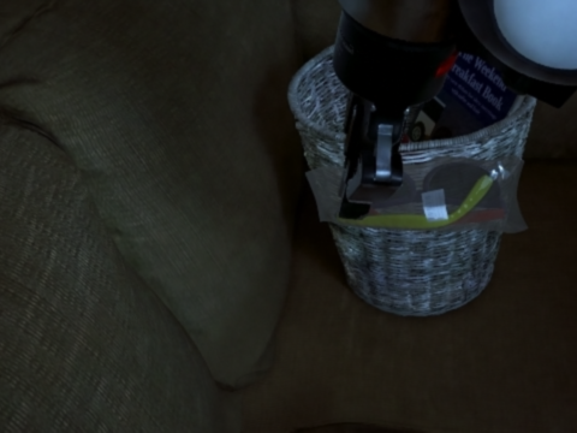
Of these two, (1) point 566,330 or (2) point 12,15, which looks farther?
(1) point 566,330

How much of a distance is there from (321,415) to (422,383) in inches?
4.78

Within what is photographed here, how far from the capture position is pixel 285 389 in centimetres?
103.2

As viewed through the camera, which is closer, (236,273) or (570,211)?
(236,273)

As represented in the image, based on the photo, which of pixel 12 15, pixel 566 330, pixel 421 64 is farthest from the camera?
pixel 566 330

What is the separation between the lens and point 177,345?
80.3cm

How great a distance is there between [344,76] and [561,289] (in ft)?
2.13

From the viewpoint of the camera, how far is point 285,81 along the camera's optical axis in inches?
47.49

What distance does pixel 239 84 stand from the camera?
1049 mm

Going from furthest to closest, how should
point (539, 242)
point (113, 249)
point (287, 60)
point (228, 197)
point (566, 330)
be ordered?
point (287, 60), point (539, 242), point (566, 330), point (228, 197), point (113, 249)

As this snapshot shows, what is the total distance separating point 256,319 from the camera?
101.6 centimetres

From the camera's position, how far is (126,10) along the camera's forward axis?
3.105 feet

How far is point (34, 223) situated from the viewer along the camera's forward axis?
685 millimetres

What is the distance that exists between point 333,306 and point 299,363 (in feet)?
0.31

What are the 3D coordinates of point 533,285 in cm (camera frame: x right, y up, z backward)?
(30.7, -8.7, -109.3)

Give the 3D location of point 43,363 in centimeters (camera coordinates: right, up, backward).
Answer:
(-17.6, -10.6, -61.1)

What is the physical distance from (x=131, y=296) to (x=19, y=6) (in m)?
0.36

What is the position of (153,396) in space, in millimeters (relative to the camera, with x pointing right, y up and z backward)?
(-111, -148, -705)

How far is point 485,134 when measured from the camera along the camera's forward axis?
86.6 centimetres

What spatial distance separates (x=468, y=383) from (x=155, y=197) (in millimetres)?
413

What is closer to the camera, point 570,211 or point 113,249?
point 113,249

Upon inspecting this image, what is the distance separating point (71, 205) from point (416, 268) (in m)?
0.44

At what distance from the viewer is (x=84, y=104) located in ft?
2.71
